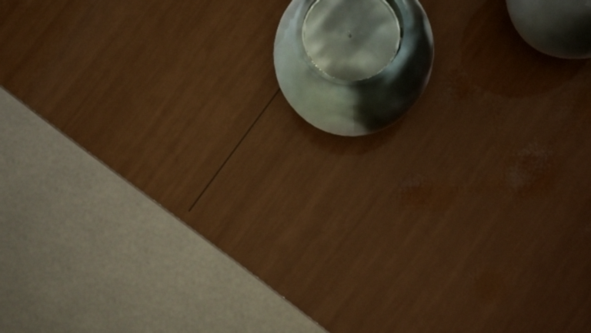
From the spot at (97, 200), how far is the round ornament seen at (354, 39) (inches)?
The distance is about 40.2 in.
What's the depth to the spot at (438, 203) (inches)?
The spot at (438, 203) sits about 8.9 in away.
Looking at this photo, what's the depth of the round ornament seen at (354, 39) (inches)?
7.1 in.
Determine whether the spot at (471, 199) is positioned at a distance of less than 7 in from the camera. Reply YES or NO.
NO
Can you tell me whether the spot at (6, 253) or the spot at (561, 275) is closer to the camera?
The spot at (561, 275), I think.
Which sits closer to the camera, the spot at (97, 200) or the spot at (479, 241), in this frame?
Looks like the spot at (479, 241).
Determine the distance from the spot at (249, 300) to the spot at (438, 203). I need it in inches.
Straight line: 33.8 in.
